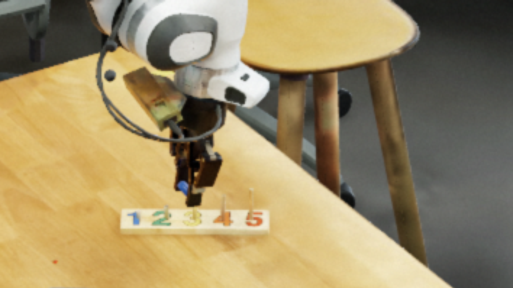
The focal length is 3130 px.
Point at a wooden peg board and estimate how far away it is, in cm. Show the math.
Location: (144, 220)
Edges: (121, 212), (269, 212)
Size in pixels = 269 − 121 = 148 px
True size ≈ 21.5 cm
Distance = focal length × true size / size in pixels = 3130 × 21.5 / 148 = 454.7 cm
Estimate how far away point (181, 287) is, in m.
4.435
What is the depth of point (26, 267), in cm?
449.1
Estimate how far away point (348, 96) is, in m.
6.384
